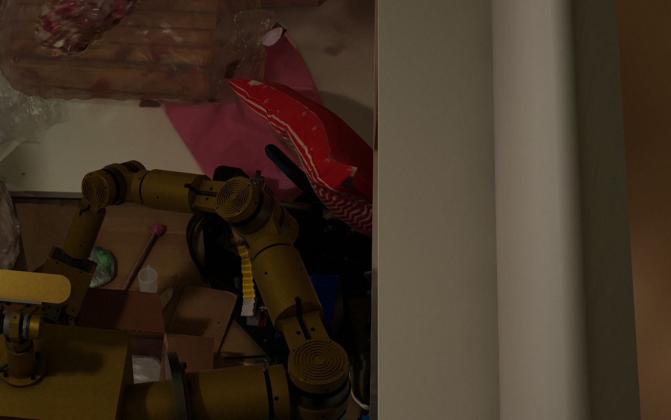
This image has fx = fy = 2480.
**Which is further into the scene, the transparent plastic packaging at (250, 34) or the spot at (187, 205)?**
transparent plastic packaging at (250, 34)

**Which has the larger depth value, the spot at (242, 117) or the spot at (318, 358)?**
spot at (242, 117)

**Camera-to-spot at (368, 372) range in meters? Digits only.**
4.37

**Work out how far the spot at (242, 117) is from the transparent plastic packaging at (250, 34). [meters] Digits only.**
0.17

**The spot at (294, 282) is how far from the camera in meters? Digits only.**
3.88

